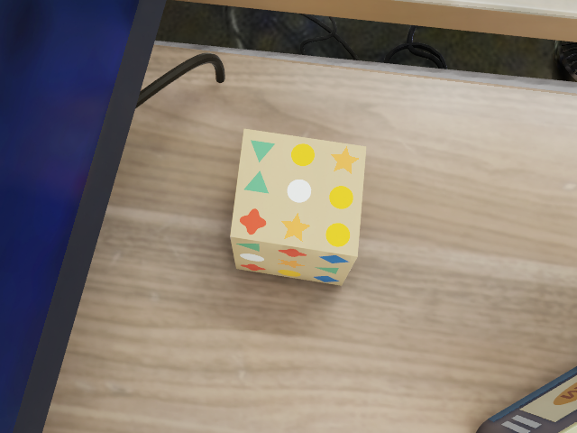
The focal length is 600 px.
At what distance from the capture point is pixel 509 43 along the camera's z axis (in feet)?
4.14

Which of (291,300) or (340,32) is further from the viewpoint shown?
(340,32)

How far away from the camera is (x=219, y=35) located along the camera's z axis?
128.2cm

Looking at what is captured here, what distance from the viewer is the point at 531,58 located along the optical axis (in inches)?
49.39

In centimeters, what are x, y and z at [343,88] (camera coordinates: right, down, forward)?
(3.2, -7.6, 35.4)

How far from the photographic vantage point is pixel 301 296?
1.076 feet

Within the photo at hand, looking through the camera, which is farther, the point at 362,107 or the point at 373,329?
the point at 362,107

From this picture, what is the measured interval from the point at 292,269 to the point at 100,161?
0.12 m

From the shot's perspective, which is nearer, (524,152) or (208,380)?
(208,380)

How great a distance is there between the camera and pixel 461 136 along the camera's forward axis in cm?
34.6

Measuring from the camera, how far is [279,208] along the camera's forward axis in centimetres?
27.7

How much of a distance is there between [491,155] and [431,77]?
0.193 ft

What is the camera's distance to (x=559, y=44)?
1177 mm

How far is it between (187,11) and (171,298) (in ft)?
3.59

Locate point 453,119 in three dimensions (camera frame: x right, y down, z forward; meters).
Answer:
(0.096, -0.057, 0.349)

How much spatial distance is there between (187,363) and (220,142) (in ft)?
0.42

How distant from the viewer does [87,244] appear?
22.4 centimetres

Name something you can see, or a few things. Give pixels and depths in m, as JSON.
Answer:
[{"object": "puzzle cube", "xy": [279, 223], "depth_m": 0.275}]
